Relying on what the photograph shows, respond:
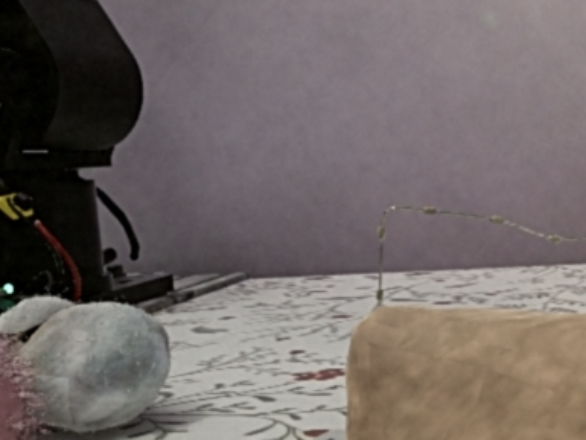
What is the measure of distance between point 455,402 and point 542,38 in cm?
63.4

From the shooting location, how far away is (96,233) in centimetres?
58.7

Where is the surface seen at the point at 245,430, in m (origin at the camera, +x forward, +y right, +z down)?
(0.283, -0.012, 0.053)

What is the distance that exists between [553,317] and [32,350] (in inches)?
7.45

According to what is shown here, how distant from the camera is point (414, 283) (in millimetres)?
621

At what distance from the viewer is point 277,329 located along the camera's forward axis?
470mm

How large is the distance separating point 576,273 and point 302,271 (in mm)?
217

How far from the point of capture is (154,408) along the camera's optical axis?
0.319 metres

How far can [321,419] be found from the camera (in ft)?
0.946

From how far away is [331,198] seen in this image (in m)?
0.766

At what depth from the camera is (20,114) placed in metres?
0.541

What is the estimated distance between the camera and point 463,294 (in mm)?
552

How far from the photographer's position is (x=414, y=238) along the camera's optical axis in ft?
2.467

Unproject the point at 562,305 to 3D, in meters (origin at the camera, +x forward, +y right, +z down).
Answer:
(0.484, 0.118, 0.037)

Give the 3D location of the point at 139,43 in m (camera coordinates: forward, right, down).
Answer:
(0.796, -0.106, -0.121)

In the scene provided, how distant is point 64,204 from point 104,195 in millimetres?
94
